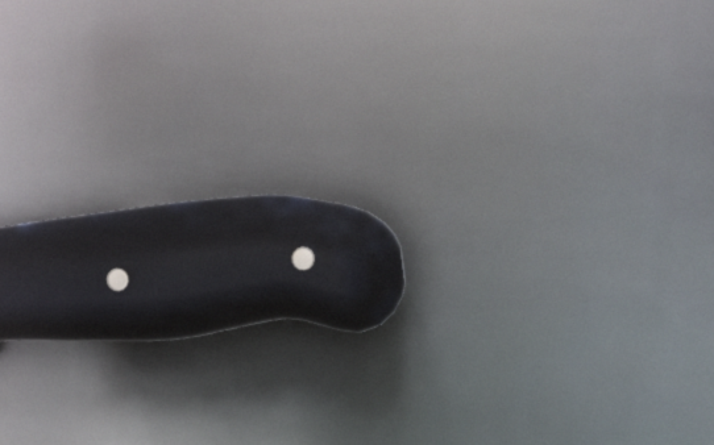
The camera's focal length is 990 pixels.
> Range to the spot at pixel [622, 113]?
Estimated at 22.6 centimeters.
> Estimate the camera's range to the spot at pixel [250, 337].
The depth is 23.1 centimeters.
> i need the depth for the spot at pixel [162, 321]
Looks like 21.2 centimeters.
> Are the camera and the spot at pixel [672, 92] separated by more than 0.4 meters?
No.
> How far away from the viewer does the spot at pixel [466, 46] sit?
Depth: 22.9 centimeters.
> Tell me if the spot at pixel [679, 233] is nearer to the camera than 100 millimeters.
No.
